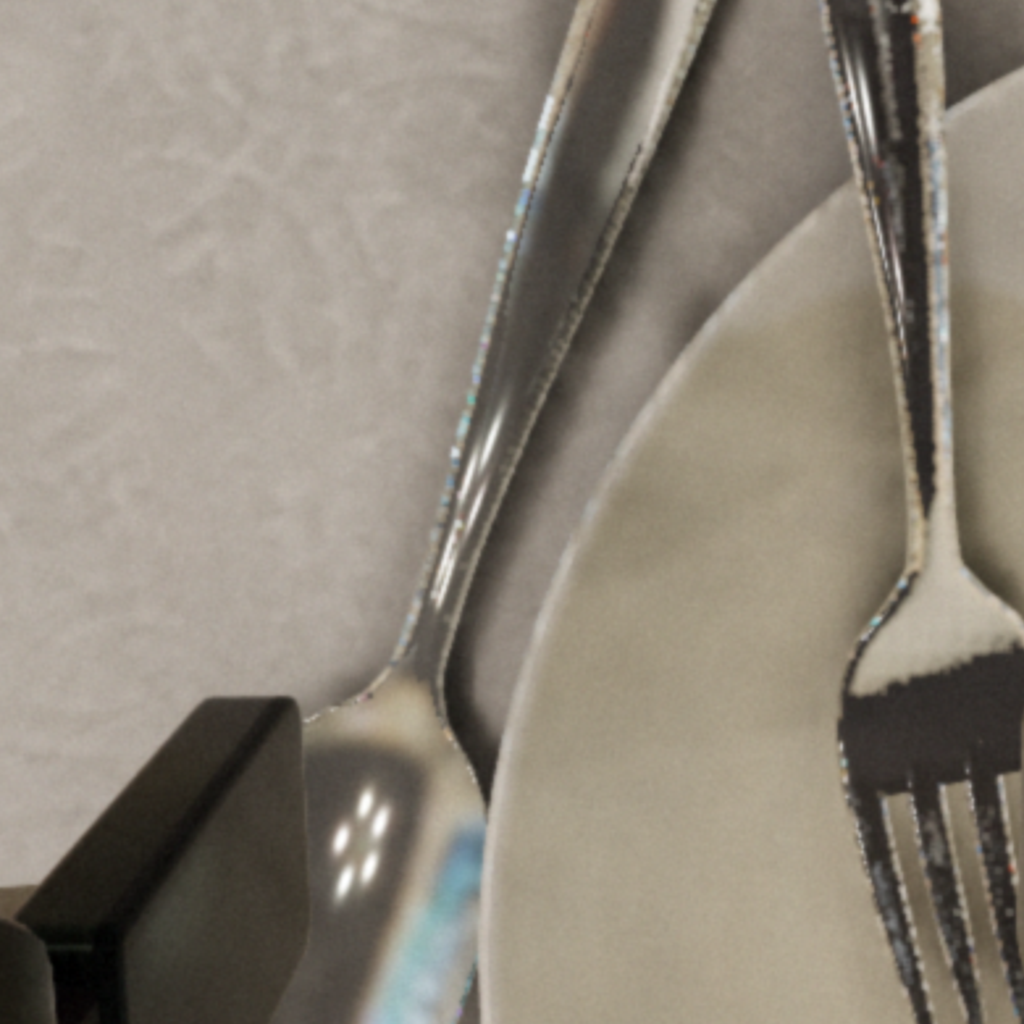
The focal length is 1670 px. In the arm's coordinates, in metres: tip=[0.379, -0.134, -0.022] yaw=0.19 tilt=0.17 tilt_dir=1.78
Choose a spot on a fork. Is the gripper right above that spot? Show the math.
Fork: at (962, 699)
Spot straight below the gripper: (689, 662)
Error right in the image ≈ 0.033 m
Error up in the image ≈ -0.005 m
Image right, in the arm's axes = (cos(yaw), sin(yaw)) = (cos(0.19), sin(0.19)) = (0.982, 0.189)
Image up, in the arm's axes = (-sin(yaw), cos(yaw)) = (-0.189, 0.982)
Move = error right · image right + error up · image up = 0.033 · (0.982, 0.189) + (-0.005) · (-0.189, 0.982) = (0.033, 0.001) m
Goal = tip + move = (0.379, -0.134) + (0.033, 0.001) = (0.412, -0.133) m
Length of the move = √(0.033² + 0.001²) = 0.033 m
Lined up (within 0.02 m)? 0.033 ≥ 0.02, so no
